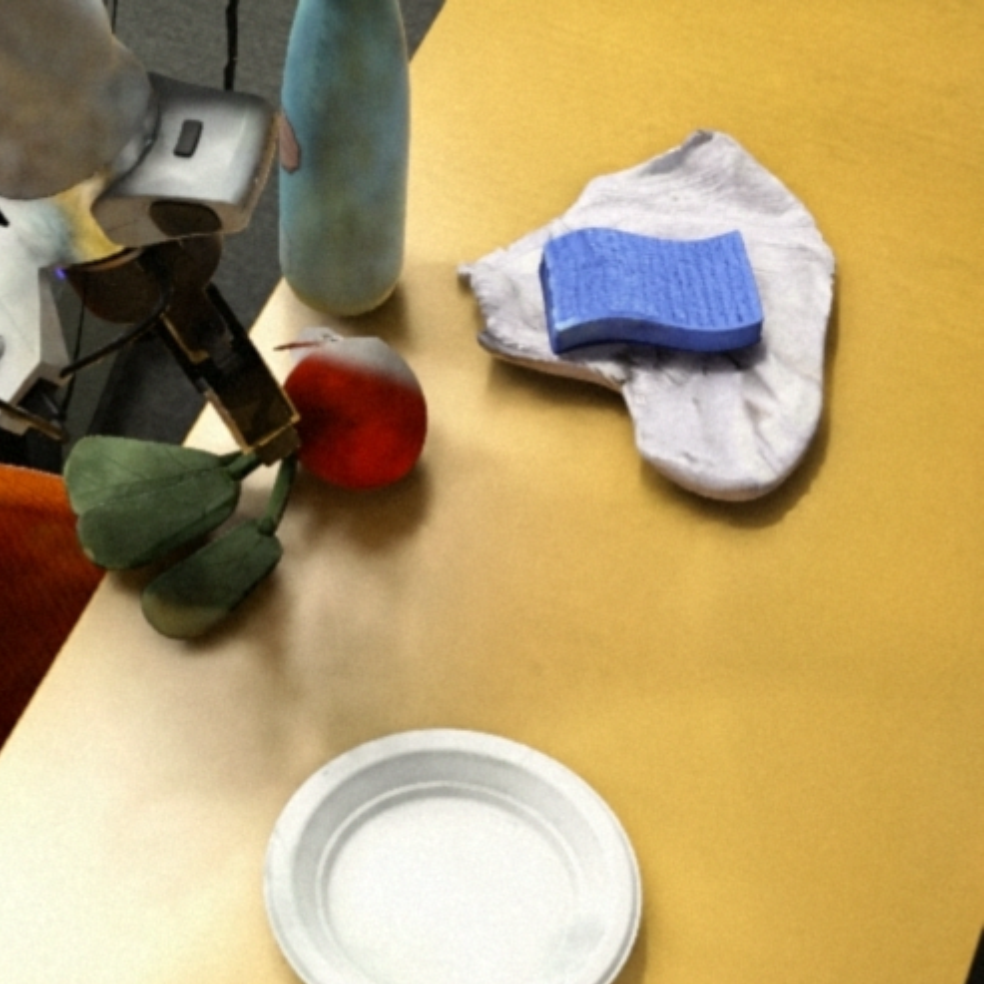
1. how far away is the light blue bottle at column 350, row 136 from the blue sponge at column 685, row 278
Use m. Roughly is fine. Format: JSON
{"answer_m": 0.2}
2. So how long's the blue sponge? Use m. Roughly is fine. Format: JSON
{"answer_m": 0.1}
